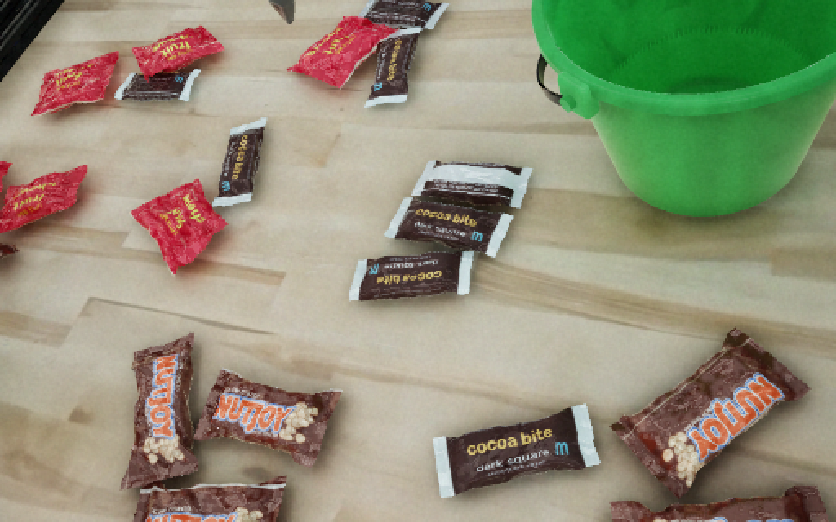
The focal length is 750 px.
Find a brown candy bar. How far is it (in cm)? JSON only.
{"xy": [720, 397], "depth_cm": 36.2}
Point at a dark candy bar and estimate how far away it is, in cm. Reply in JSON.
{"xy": [386, 74], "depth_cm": 57.8}
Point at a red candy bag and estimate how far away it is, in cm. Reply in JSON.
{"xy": [62, 82], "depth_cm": 70.2}
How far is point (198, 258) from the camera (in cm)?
54.8
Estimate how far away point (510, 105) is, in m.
0.538
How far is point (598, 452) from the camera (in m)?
0.384
